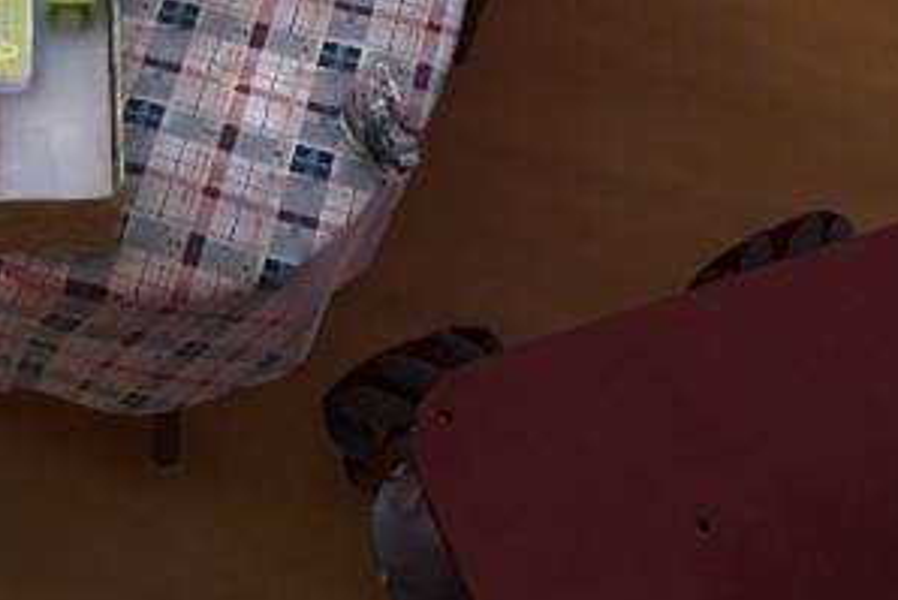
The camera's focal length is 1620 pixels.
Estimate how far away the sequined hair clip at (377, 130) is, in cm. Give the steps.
Physical size: about 6.8 cm
Endpoints: (359, 84), (398, 183)
Apparent size = sqrt((398 - 359)^2 + (183 - 84)^2) = 106 px
Depth = focal length * physical size / apparent size = 1620 * 6.8 / 106 = 103.9 cm
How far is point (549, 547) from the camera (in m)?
1.142
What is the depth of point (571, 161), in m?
1.723
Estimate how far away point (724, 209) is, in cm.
171.1
